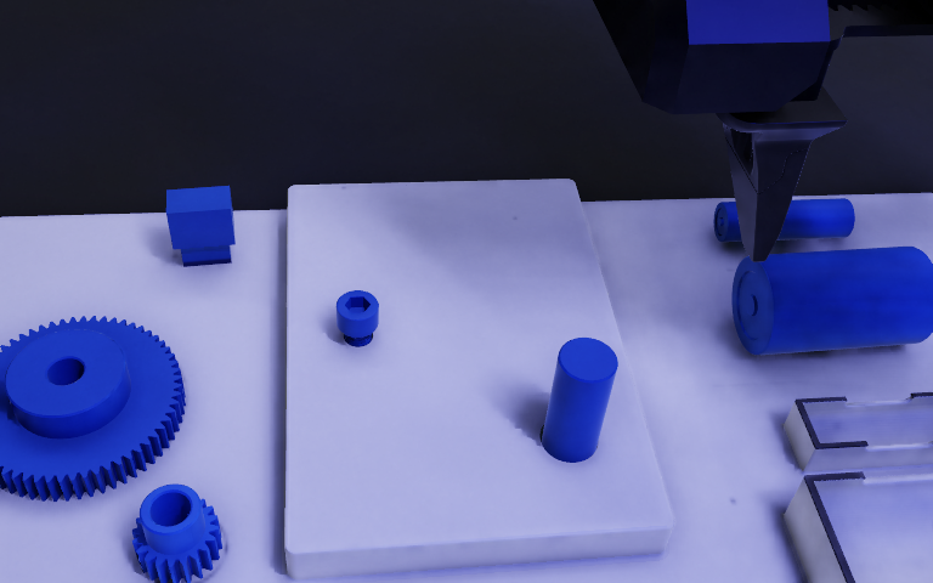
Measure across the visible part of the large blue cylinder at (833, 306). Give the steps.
Real size ≈ 3.3 cm
Endpoints: (829, 250), (837, 349)
Size in the image = √((837 − 829)² + (349 − 250)²) = 99 px
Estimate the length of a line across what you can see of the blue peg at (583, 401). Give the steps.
Real size ≈ 1.6 cm
Endpoints: (550, 393), (607, 407)
Size in the image = √((607 − 550)² + (407 − 393)²) = 59 px
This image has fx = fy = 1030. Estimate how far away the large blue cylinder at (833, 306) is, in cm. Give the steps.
Distance from the camera = focal length × real size / size in the image = 1030 × 3.3 / 99 = 34.3 cm
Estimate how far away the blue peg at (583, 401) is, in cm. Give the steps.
Distance from the camera = focal length × real size / size in the image = 1030 × 1.6 / 59 = 27.9 cm
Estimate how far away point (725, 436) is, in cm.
32.1
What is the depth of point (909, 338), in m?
0.338
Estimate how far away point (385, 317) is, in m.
0.327
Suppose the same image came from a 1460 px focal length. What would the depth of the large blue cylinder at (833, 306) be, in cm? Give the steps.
Distance from the camera = focal length × real size / size in the image = 1460 × 3.3 / 99 = 48.7 cm
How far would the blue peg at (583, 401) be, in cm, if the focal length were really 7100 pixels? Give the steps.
Distance from the camera = focal length × real size / size in the image = 7100 × 1.6 / 59 = 192.5 cm
